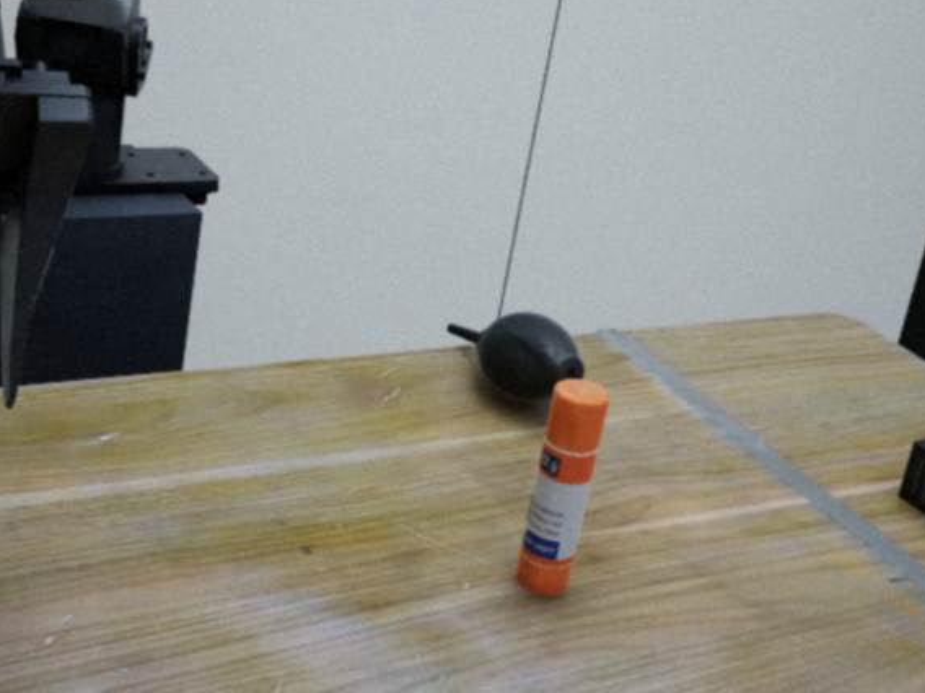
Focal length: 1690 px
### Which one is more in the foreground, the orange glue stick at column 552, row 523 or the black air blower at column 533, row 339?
The orange glue stick sits closer.

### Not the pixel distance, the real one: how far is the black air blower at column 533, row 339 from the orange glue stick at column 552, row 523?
Straight line: 18.9 cm.

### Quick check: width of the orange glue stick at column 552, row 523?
It measures about 2.6 cm.

